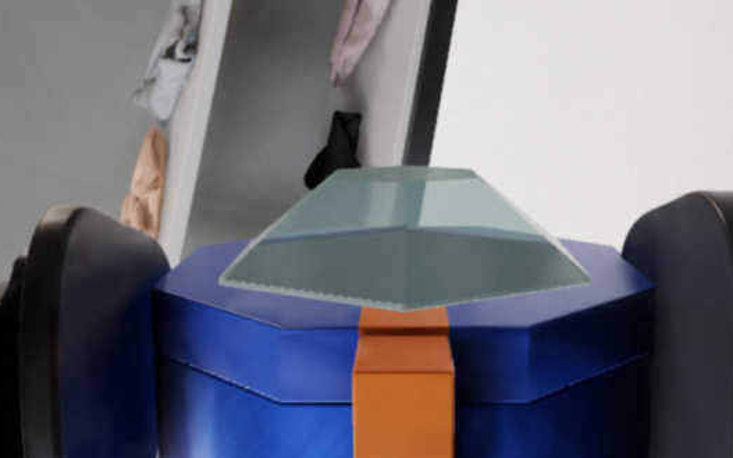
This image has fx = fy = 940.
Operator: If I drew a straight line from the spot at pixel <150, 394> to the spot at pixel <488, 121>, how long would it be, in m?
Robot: 0.455 metres
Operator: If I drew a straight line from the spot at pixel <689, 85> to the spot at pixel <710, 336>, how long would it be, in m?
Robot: 0.320 metres
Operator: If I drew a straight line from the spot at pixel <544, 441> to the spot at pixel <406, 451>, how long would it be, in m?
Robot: 0.020 metres
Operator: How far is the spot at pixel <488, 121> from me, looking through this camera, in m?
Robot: 0.555 metres
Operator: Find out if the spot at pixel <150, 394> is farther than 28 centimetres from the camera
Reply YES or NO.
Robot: NO
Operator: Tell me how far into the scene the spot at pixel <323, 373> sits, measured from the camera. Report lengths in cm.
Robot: 9.4 centimetres
